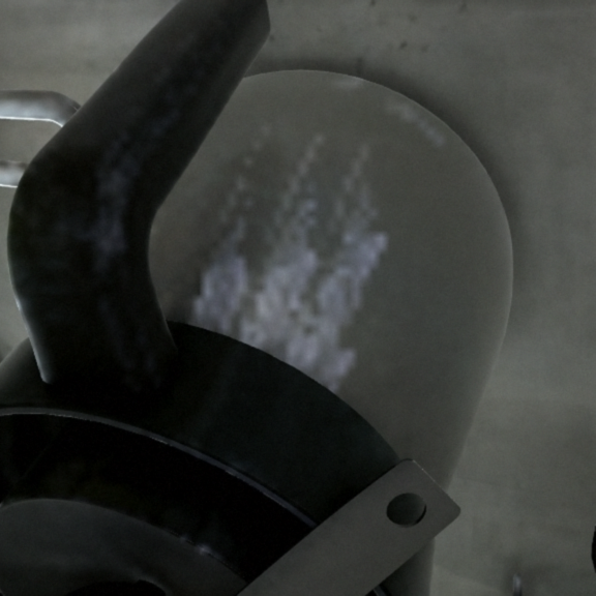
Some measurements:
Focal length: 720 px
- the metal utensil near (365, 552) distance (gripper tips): 8 cm
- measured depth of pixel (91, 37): 29 cm
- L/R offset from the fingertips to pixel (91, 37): Left 4 cm
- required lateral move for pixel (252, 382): Right
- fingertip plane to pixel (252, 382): 7 cm
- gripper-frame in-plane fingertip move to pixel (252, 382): Right 1 cm and down 3 cm
